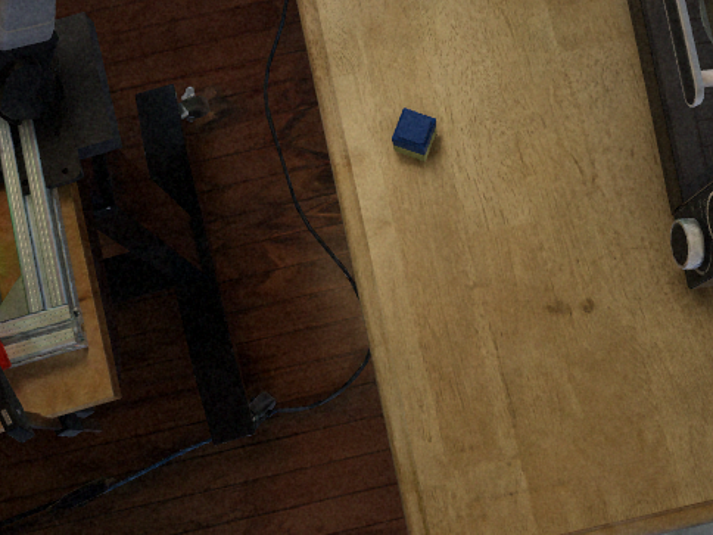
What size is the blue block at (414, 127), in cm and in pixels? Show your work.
True span ≈ 3.6 cm
Endpoints: (407, 150), (420, 113)
Apparent span = √((420 − 407)² + (150 − 113)²) = 39 px
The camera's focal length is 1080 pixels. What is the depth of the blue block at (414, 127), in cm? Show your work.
Depth = focal length × true span / apparent span = 1080 × 3.6 / 39 = 99.7 cm
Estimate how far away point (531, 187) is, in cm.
100.6
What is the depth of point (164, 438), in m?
1.860
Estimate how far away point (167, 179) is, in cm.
182.6
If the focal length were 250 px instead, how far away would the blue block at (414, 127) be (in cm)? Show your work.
Depth = focal length × true span / apparent span = 250 × 3.6 / 39 = 23.1 cm
